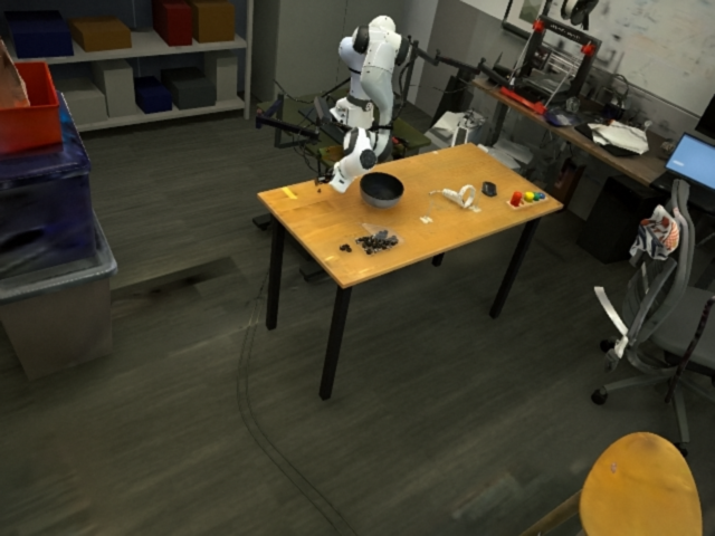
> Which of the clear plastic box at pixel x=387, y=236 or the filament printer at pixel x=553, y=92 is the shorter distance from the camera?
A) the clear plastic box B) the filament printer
A) the clear plastic box
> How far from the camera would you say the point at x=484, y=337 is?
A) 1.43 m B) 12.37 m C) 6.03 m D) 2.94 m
D) 2.94 m
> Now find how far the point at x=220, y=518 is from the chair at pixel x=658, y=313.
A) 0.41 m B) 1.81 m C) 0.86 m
B) 1.81 m
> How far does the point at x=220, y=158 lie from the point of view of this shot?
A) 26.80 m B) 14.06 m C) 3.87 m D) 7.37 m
C) 3.87 m
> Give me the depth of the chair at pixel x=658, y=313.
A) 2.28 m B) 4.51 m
A) 2.28 m
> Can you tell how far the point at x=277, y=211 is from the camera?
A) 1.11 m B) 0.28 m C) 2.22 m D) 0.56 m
C) 2.22 m
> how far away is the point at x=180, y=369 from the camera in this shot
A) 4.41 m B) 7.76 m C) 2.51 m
C) 2.51 m
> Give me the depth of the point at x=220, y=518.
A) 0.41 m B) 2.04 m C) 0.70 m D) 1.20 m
B) 2.04 m
